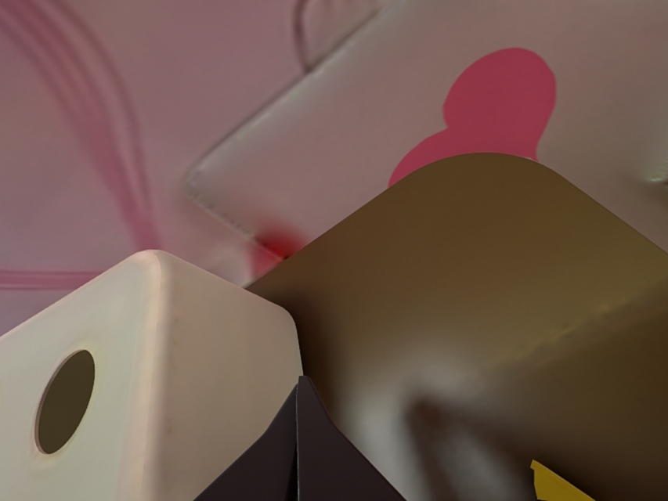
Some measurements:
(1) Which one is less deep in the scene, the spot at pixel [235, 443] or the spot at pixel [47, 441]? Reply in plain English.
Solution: The spot at pixel [235, 443].
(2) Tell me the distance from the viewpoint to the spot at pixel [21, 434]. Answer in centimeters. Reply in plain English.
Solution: Maybe 11.4 centimeters.
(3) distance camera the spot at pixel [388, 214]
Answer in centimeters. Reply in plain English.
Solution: About 18.7 centimeters from the camera.
